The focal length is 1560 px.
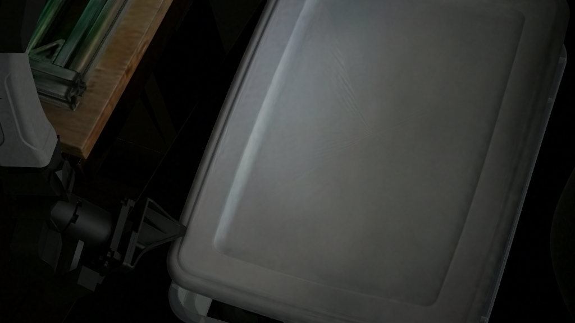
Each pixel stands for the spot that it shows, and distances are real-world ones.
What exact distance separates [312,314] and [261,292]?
7.3cm

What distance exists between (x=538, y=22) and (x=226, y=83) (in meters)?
0.483

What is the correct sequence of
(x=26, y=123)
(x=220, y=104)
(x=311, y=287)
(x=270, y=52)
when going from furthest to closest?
1. (x=220, y=104)
2. (x=270, y=52)
3. (x=311, y=287)
4. (x=26, y=123)

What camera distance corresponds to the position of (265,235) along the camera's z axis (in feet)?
6.679

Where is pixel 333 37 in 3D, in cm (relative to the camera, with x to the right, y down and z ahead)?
(6.4, -17.2, 217.6)

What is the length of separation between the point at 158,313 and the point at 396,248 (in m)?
0.368

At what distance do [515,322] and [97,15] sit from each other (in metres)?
0.687

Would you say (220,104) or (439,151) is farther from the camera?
(220,104)

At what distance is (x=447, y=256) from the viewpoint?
1.994 m

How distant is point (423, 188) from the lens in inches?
80.82

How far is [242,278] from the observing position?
1999 mm

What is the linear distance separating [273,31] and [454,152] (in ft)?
1.025

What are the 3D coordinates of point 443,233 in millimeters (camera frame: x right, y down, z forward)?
(201, 93, 2013)

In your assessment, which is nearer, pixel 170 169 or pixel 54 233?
pixel 54 233

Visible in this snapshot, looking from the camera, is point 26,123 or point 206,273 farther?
point 206,273

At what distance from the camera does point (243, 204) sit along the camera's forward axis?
81.08 inches

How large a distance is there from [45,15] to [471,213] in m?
0.609

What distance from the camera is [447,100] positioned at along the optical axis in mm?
2114

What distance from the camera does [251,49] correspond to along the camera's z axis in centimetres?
216.8

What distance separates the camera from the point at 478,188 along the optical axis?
203.2 cm

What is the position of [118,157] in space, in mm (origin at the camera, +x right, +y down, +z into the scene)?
(-292, -6, 2709)

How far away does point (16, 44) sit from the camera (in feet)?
5.609

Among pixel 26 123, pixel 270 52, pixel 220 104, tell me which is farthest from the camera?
pixel 220 104
